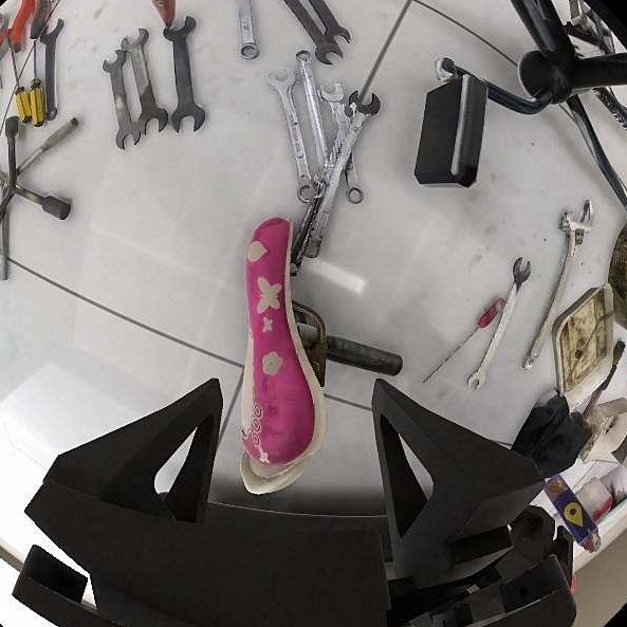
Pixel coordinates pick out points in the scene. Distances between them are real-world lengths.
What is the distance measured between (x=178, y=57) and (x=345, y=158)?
0.599 feet

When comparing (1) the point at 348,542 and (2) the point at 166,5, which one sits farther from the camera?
(2) the point at 166,5

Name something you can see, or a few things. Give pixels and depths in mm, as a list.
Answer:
- greasy plastic tray [592,317]: 283 mm
- silver adjustable wrench [574,243]: 242 mm
- black rag [551,432]: 310 mm
- silver spanner [250,32]: 173 mm

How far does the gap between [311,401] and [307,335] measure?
0.06m

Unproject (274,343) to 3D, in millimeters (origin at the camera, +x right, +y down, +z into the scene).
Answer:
(-27, 20, 202)

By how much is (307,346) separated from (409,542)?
6.70 inches

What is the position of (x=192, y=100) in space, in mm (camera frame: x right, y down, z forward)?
(-101, -182, 194)

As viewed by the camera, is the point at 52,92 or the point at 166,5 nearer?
the point at 166,5

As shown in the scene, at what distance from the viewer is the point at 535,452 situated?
0.32 m

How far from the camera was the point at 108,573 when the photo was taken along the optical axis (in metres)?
0.03

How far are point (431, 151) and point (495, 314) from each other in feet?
0.60

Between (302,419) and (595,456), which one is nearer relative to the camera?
(302,419)

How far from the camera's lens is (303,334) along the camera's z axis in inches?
8.98

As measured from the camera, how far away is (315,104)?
202 mm

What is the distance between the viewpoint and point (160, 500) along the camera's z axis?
0.196ft

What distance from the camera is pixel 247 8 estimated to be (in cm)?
16.2

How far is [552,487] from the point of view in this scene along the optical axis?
0.39 m

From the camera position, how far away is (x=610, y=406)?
33.2cm
